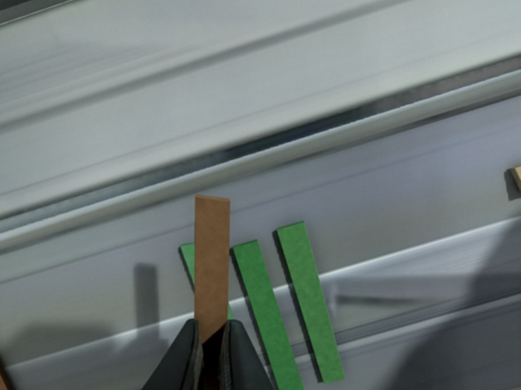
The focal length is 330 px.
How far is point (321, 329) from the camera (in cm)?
14.8
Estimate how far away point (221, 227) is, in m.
0.09
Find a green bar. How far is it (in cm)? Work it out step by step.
Location: (256, 263)
Opposite edges: (256, 322), (280, 314)
Size in the image = √((280 − 256)² + (322 − 314)²) = 25 px
Real size ≈ 1.1 cm
Depth = focal length × real size / size in the image = 330 × 1.1 / 25 = 14.5 cm
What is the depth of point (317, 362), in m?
0.15
